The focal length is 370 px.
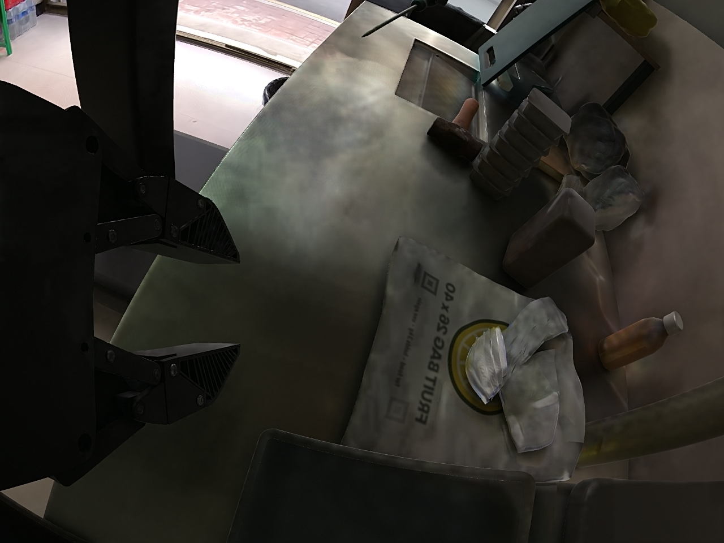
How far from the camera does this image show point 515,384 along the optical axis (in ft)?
0.981

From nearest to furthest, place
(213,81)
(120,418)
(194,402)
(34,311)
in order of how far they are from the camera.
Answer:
(34,311)
(120,418)
(194,402)
(213,81)

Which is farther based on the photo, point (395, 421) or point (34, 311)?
point (395, 421)

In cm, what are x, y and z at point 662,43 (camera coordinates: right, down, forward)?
(64.5, -49.0, 49.5)

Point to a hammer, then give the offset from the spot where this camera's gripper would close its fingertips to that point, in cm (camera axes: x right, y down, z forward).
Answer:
(464, 147), offset (22.1, -19.8, 29.9)

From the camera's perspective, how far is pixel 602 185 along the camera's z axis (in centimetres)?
51.4

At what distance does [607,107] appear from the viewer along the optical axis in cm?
62.6

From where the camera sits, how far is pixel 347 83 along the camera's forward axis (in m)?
0.506

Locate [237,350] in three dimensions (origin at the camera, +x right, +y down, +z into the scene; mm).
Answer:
(-64, 41, 180)

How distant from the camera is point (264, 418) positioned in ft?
0.842

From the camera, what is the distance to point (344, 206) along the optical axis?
38.4 cm

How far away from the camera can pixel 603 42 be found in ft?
2.355

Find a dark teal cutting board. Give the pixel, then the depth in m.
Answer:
[530,26], 0.619 m

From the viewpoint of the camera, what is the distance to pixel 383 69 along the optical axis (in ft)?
1.866

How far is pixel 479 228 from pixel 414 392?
24.7cm

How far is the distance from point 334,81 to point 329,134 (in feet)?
0.426

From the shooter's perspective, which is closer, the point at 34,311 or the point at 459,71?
the point at 34,311

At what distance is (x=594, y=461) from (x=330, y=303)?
0.328 metres

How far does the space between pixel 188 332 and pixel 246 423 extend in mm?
85
